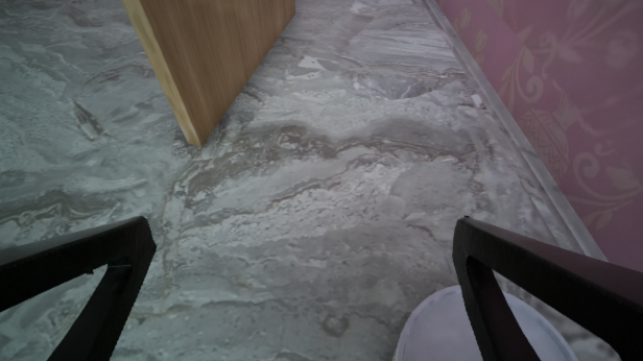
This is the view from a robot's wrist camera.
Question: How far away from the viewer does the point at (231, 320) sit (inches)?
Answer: 7.0 in

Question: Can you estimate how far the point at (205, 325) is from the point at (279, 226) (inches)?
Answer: 2.7 in

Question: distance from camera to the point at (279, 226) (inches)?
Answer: 8.3 in

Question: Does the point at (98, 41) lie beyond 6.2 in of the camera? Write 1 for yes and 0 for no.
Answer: 1

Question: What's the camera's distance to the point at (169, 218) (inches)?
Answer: 8.4 in

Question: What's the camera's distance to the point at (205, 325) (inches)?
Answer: 7.0 in

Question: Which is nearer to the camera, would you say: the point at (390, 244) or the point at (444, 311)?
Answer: the point at (444, 311)

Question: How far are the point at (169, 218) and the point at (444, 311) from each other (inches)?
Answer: 6.7 in

